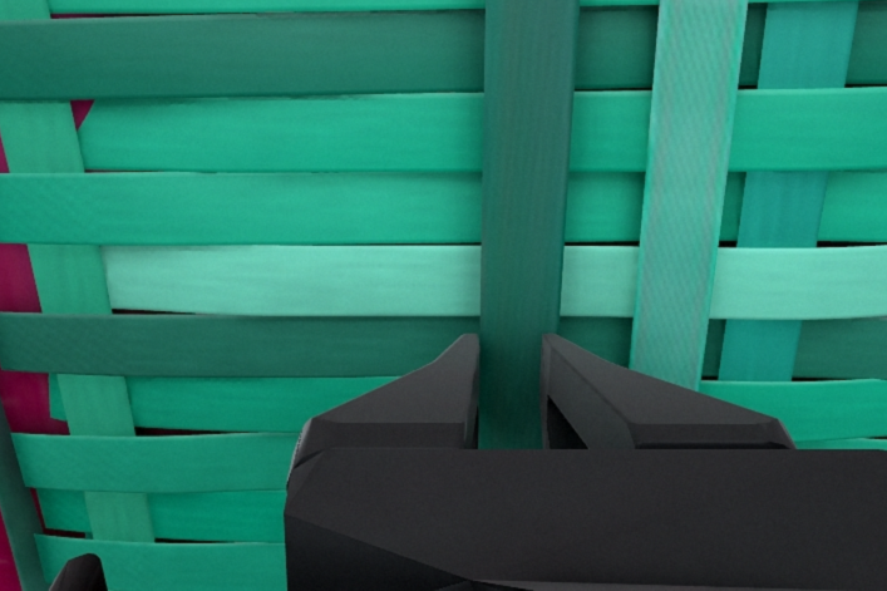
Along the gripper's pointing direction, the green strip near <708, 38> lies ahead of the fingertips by one centimetre.
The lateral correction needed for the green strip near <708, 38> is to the right.
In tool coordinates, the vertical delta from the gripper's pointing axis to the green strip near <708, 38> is six centimetres up.
